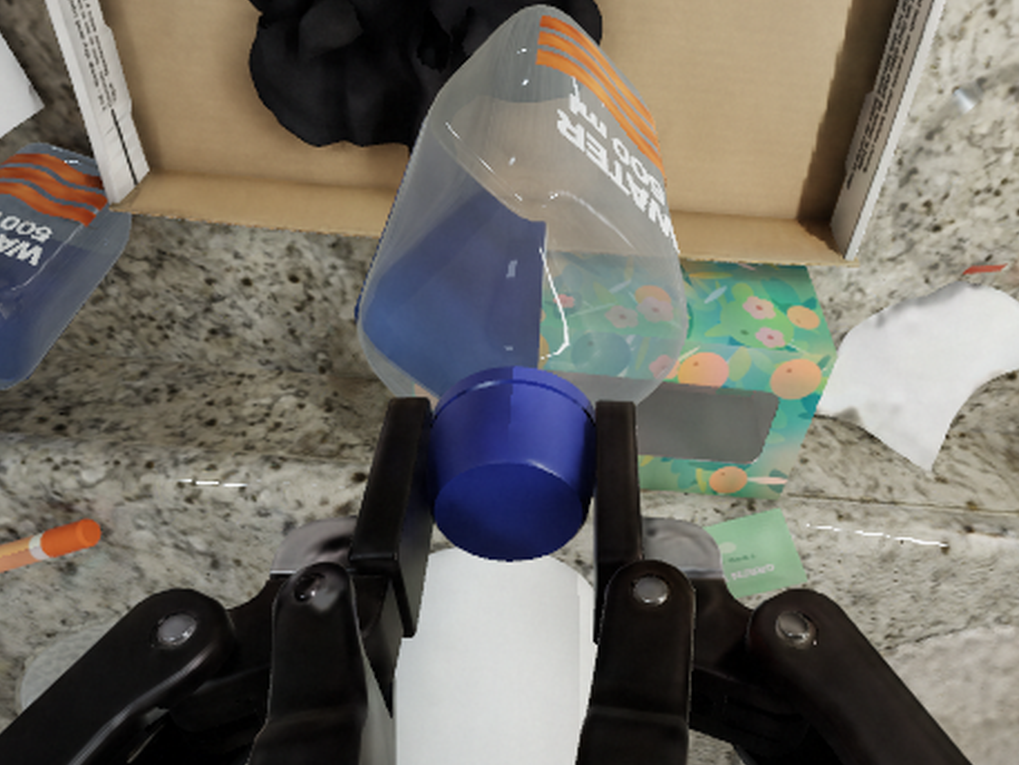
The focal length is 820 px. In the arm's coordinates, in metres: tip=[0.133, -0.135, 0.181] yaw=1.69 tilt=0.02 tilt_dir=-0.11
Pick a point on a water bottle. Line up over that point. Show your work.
Water bottle: pixel (18, 273)
Spot straight below the gripper: (546, 121)
Error right in the picture: about -0.248 m
Error up in the picture: about -0.094 m
Picture right, in the arm's axes = (cos(yaw), sin(yaw)) = (cos(1.69), sin(1.69)) = (-0.119, 0.993)
Picture up, in the arm's axes = (-sin(yaw), cos(yaw)) = (-0.993, -0.119)
Move = error right * picture right + error up * picture up = -0.248 * (-0.119, 0.993) + (-0.094) * (-0.993, -0.119) = (0.123, -0.235) m
New position = tip + move = (0.133, -0.135) + (0.123, -0.235) = (0.256, -0.370) m
Distance to move = sqrt(0.123^2 + (-0.235)^2) = 0.265 m
Lined up before the move (within 0.02 m)? 0.265 >= 0.02, so no
